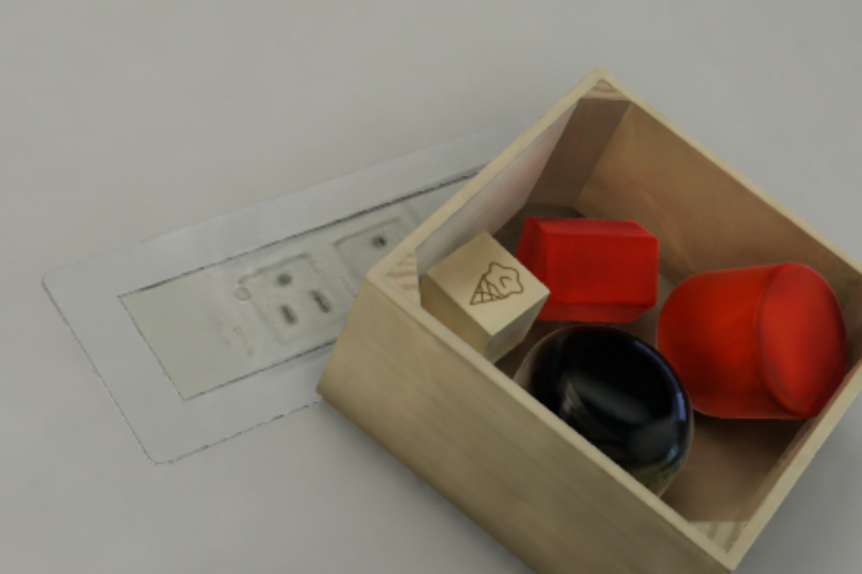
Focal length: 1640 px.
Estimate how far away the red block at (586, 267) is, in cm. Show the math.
Actual span ~ 3.5 cm
Edges: (584, 321), (588, 218)
Span in pixels = sqrt((588 - 584)**2 + (321 - 218)**2) = 103 px
Depth = focal length * actual span / span in pixels = 1640 * 3.5 / 103 = 55.7 cm
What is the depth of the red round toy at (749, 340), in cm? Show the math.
Actual span ~ 6.1 cm
Edges: (655, 340), (846, 340)
Span in pixels = 846 - 655 = 191 px
Depth = focal length * actual span / span in pixels = 1640 * 6.1 / 191 = 52.4 cm
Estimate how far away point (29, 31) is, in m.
0.56
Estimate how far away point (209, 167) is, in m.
0.55
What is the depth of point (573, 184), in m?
0.57
